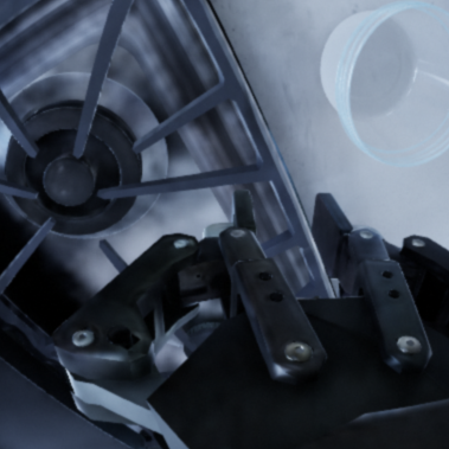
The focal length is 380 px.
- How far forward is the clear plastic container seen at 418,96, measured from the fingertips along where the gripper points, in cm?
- 14.3 centimetres
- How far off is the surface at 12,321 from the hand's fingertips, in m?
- 0.275 metres
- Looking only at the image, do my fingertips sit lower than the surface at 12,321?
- no
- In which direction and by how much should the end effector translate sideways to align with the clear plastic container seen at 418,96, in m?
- 0.142 metres to the right
